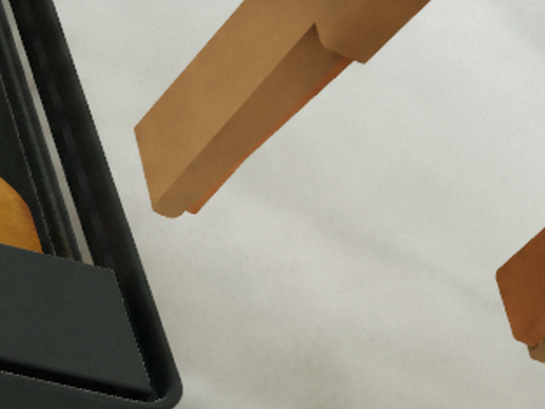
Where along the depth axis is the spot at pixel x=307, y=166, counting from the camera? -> The z-distance from the camera to the spot at pixel x=307, y=166 is 605 mm.
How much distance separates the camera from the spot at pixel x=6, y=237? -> The image puts the spot at pixel x=6, y=237 at a depth of 530 mm.
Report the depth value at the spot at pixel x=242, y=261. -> Relative to the camera, the spot at pixel x=242, y=261 sits at a depth of 572 mm.
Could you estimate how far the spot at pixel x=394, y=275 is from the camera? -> The camera is separated from the spot at pixel x=394, y=275 by 589 mm.
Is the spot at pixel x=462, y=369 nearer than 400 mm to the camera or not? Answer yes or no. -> no
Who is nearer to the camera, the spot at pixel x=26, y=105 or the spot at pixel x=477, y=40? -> Comparing the spot at pixel x=26, y=105 and the spot at pixel x=477, y=40, the smaller distance from the camera belongs to the spot at pixel x=26, y=105.
